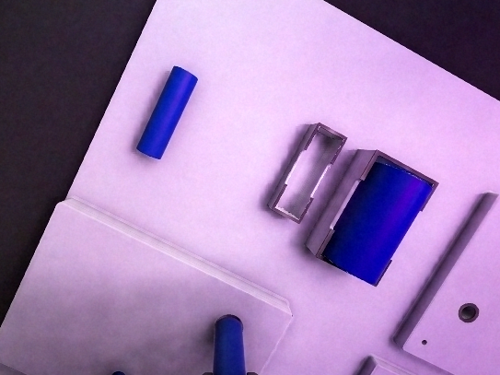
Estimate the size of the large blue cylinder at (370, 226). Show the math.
Actual span ≈ 5.8 cm
Endpoints: (345, 270), (405, 170)
Apparent span = √((405 − 345)² + (270 − 170)²) = 117 px
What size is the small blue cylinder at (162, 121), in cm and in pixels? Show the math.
Actual span ≈ 4.9 cm
Endpoints: (147, 155), (186, 70)
Apparent span = √((186 − 147)² + (155 − 70)²) = 94 px
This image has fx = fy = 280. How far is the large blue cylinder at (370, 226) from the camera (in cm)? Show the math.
Distance from the camera = focal length × actual span / apparent span = 280 × 5.8 / 117 = 13.9 cm
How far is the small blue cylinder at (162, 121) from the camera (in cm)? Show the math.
Distance from the camera = focal length × actual span / apparent span = 280 × 4.9 / 94 = 14.6 cm
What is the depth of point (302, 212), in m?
0.159
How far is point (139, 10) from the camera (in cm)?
16.3
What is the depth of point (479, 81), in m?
0.170
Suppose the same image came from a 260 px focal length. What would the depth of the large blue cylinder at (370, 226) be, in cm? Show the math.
Distance from the camera = focal length × actual span / apparent span = 260 × 5.8 / 117 = 12.9 cm
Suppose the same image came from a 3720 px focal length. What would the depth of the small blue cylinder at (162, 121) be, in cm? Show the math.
Distance from the camera = focal length × actual span / apparent span = 3720 × 4.9 / 94 = 193.9 cm
